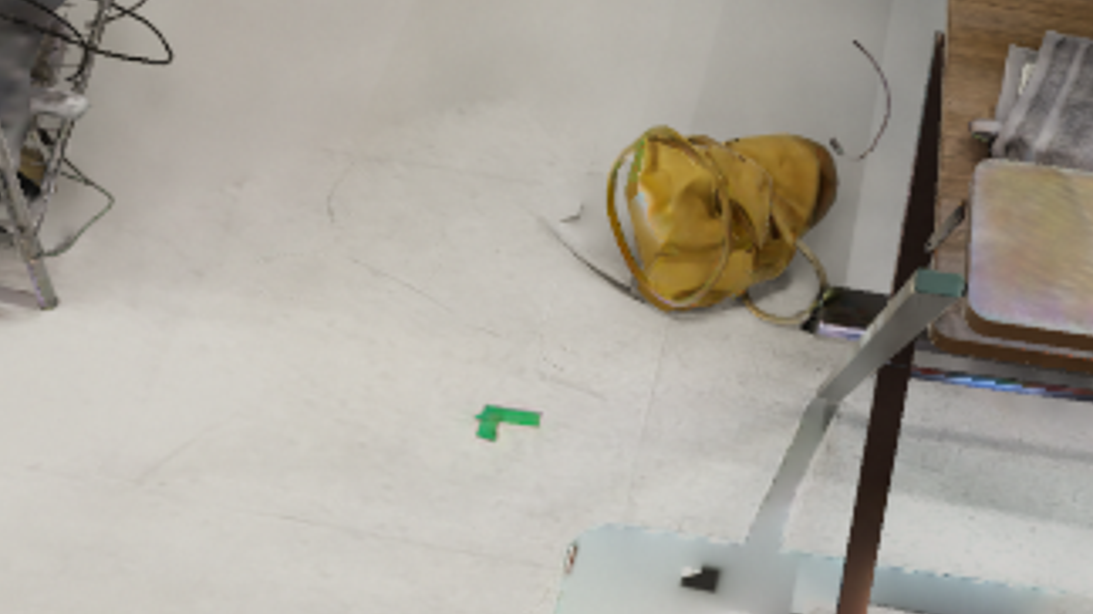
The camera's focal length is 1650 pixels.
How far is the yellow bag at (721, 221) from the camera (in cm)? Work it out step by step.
True size ~ 27.9 cm
Edge pixels: (607, 211), (809, 230)
Size in the image = sqrt((809 - 607)**2 + (230 - 211)**2) = 203 px
Distance from the camera = focal length * true size / size in the image = 1650 * 27.9 / 203 = 226.8 cm
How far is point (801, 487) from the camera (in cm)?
197.4
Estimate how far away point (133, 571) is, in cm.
186.5
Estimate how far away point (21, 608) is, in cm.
183.0
